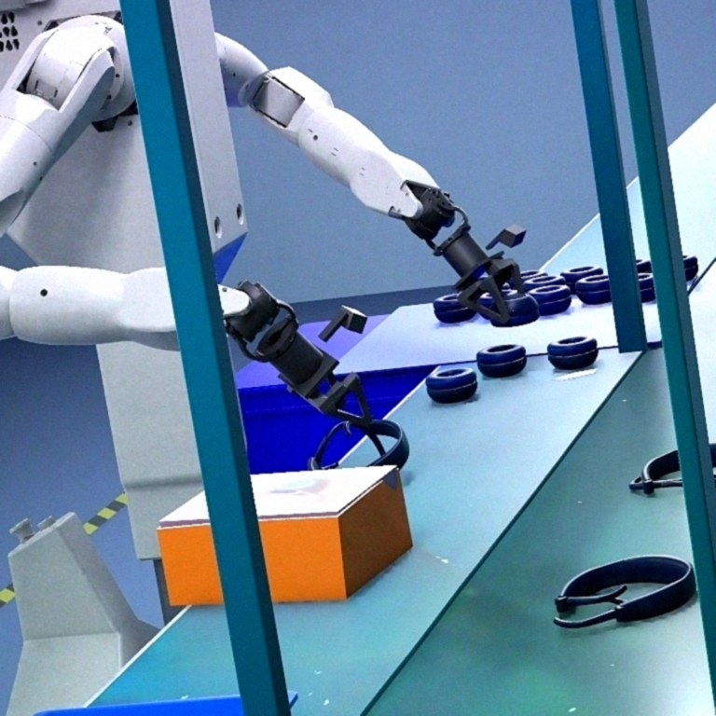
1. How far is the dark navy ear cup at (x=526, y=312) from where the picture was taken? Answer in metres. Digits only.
4.24
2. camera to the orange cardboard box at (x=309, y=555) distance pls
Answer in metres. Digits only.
3.12
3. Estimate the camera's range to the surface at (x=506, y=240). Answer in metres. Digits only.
4.23
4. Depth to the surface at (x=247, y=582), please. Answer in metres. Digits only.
2.40
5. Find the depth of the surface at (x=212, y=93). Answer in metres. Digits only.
4.01
